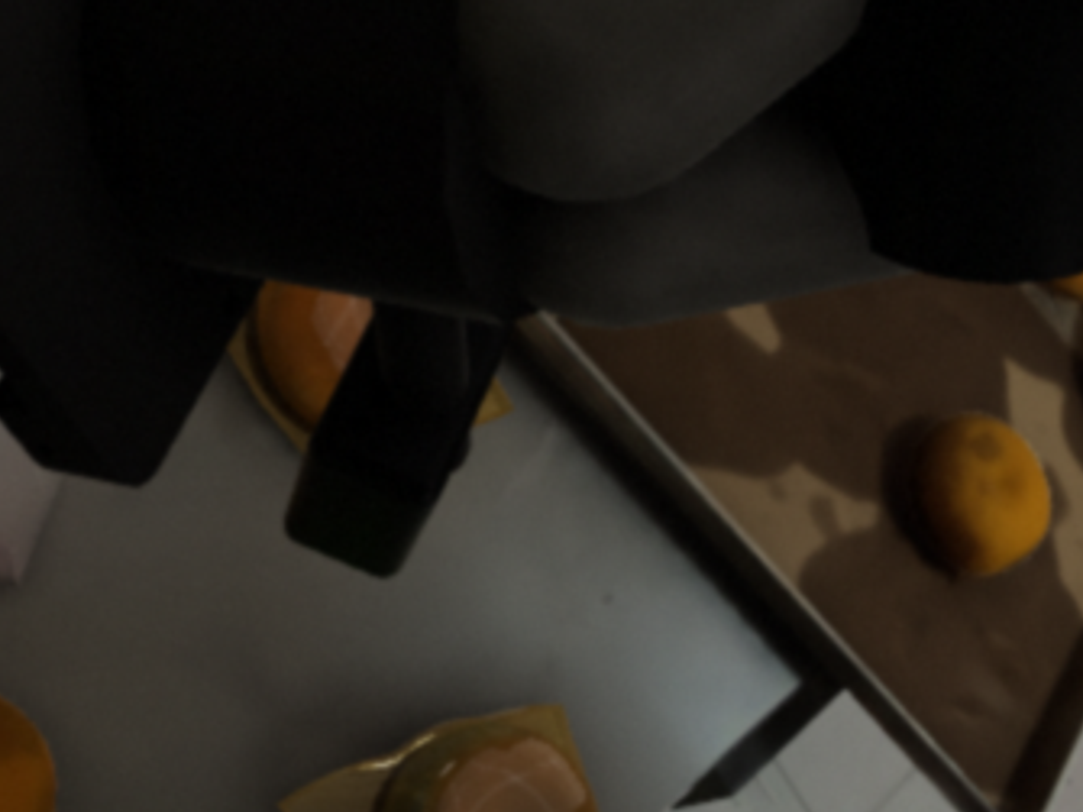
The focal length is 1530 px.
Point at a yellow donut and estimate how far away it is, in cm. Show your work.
Location: (977, 493)
Endpoints: (921, 435), (1035, 549)
Size in pixels = √((1035 - 921)² + (549 - 435)²) = 161 px
Actual size ≈ 7.8 cm
Depth = focal length × actual size / size in pixels = 1530 × 7.8 / 161 = 74.1 cm
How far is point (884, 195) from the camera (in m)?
0.189
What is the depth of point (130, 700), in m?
0.519
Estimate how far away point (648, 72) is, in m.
0.161
